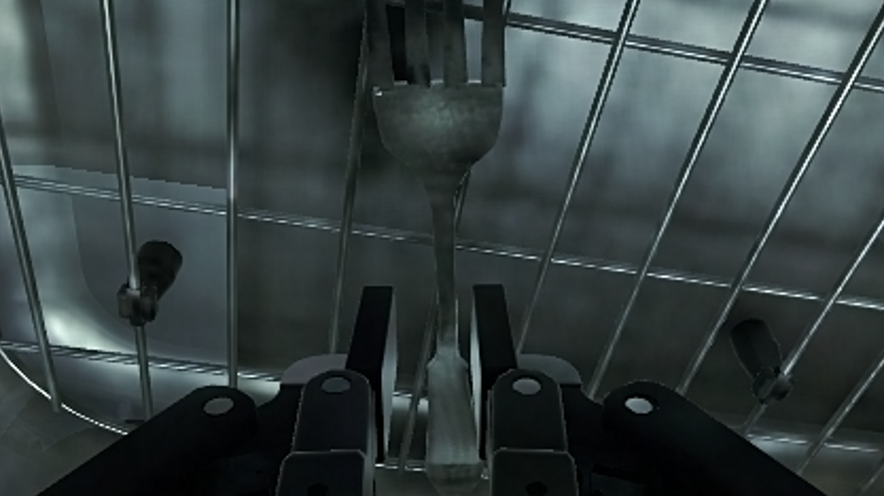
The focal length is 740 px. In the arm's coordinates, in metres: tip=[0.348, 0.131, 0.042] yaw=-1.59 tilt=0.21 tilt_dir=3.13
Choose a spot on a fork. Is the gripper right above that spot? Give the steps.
Fork: pixel (433, 143)
Going straight down, the gripper lands at: (435, 203)
Offset right in the picture ≈ 0.000 m
Offset up in the picture ≈ 0.035 m
Picture right, in the arm's axes = (cos(yaw), sin(yaw)) = (cos(-1.59), sin(-1.59)) = (-0.019, -1.000)
Picture up, in the arm's axes = (-sin(yaw), cos(yaw)) = (1.000, -0.019)
Move = offset right × picture right + offset up × picture up = 0.000 × (-0.019, -1.000) + 0.035 × (1.000, -0.019) = (0.035, -0.001) m
Goal = tip + move = (0.348, 0.131) + (0.035, -0.001) = (0.383, 0.130) m
Length of the move = √(0.035² + (-0.001)²) = 0.035 m
Lined up (within 0.02 m)? 0.035 ≥ 0.02, so no
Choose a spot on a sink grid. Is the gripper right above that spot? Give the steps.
Sink grid: pixel (749, 344)
Going straight down, the gripper lands at: (435, 203)
Offset right in the picture ≈ 0.100 m
Offset up in the picture ≈ -0.046 m
Picture right, in the arm's axes = (cos(yaw), sin(yaw)) = (cos(-1.59), sin(-1.59)) = (-0.019, -1.000)
Picture up, in the arm's axes = (-sin(yaw), cos(yaw)) = (1.000, -0.019)
Move = offset right × picture right + offset up × picture up = 0.100 × (-0.019, -1.000) + (-0.046) × (1.000, -0.019) = (-0.048, -0.099) m
Goal = tip + move = (0.348, 0.131) + (-0.048, -0.099) = (0.300, 0.032) m
Length of the move = √((-0.048)² + (-0.099)²) = 0.110 m
Lined up (within 0.02 m)? 0.110 ≥ 0.02, so no
